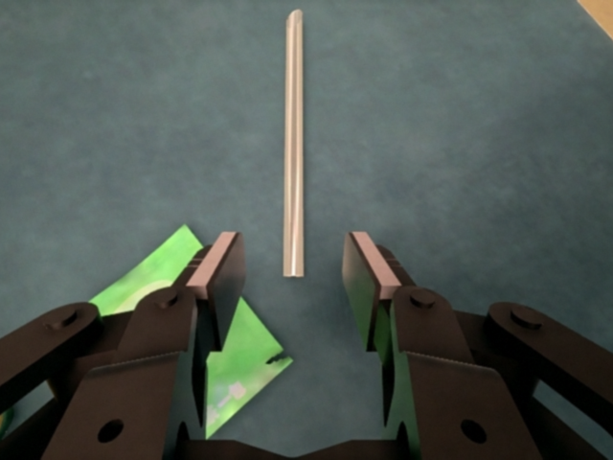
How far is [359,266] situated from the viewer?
0.265 feet

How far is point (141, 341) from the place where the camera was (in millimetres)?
46

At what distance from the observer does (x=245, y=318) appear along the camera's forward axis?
0.14 m

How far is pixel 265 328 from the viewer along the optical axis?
14.3 centimetres

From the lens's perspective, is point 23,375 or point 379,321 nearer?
point 23,375

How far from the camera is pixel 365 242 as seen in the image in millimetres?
89

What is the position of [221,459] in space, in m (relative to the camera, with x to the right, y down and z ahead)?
(-0.011, 0.029, 0.032)

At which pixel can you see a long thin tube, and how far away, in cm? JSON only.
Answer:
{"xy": [291, 141], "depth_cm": 16.2}

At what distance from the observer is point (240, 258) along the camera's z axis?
0.315ft

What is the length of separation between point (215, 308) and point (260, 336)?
0.08 metres

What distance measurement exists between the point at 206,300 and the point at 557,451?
0.08 m

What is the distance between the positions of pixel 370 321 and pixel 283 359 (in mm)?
88

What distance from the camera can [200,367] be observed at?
0.203 feet

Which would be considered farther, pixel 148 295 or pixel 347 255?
pixel 347 255

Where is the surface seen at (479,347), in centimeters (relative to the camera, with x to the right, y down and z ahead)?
(3.4, 2.4, 5.4)

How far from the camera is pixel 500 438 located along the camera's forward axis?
0.098 feet

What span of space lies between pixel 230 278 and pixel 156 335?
34 mm

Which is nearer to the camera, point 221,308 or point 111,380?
point 111,380
